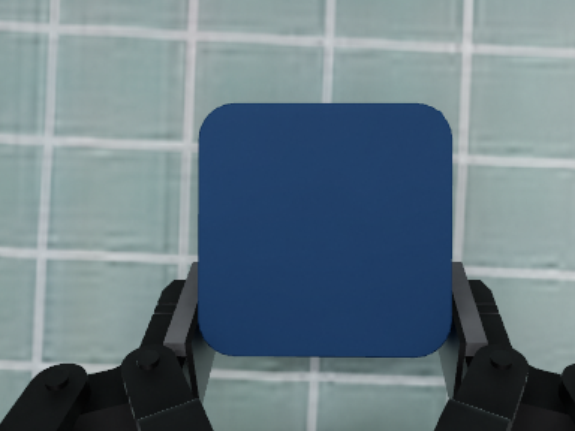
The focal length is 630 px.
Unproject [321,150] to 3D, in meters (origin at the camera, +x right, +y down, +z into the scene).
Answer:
(0.008, -0.016, 0.151)

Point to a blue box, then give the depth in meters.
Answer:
(286,184), 0.152 meters

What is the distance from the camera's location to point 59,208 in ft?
0.73

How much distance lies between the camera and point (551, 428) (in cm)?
13.3

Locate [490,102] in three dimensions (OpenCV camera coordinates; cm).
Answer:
(7.1, -4.0, 21.5)

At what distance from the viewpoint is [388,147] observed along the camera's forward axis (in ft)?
0.49

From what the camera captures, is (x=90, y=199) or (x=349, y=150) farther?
(x=90, y=199)

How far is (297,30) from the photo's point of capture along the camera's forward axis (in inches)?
8.60

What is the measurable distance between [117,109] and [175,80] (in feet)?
0.07

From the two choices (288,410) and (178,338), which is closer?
(178,338)

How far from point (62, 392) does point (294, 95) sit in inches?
4.91

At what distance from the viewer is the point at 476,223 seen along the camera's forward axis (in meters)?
0.21

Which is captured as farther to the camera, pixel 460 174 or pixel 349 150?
pixel 460 174

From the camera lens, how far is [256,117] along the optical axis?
15.2 cm

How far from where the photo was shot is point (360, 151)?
0.15 meters

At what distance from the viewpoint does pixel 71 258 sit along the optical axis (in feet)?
0.73

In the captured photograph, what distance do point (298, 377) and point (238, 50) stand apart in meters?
0.12

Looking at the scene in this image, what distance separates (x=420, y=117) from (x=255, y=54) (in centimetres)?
8.9
